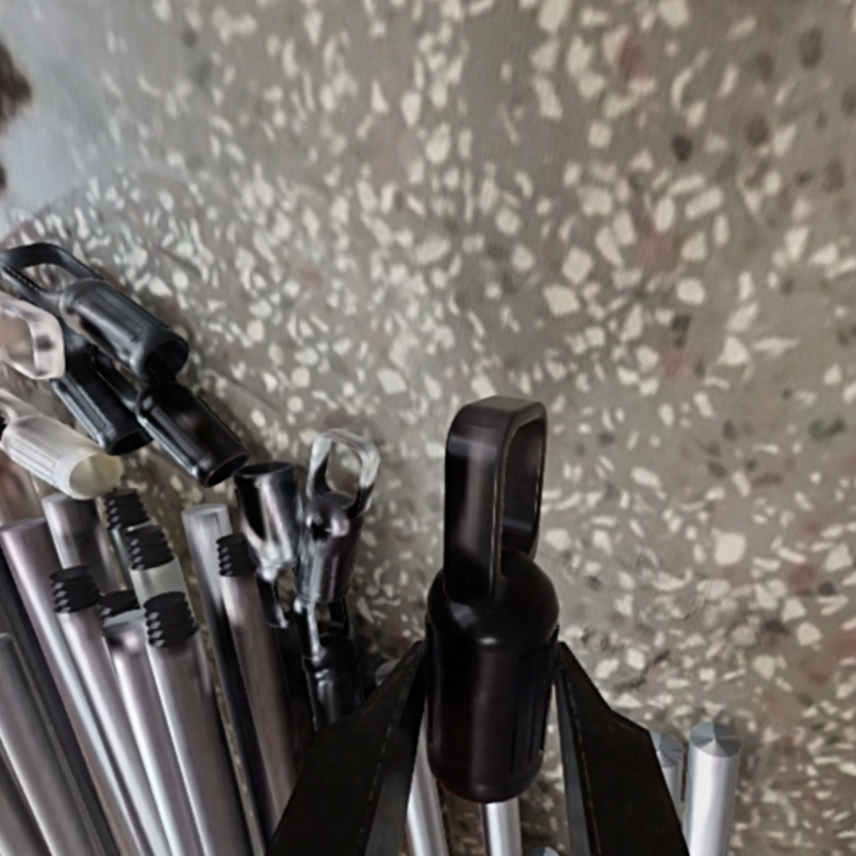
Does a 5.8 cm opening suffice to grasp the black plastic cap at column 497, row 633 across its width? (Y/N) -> Y
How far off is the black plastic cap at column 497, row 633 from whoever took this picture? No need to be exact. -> 9 cm
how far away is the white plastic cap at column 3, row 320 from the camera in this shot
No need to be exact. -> 23 cm
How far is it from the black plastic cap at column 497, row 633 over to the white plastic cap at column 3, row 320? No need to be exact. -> 28 cm
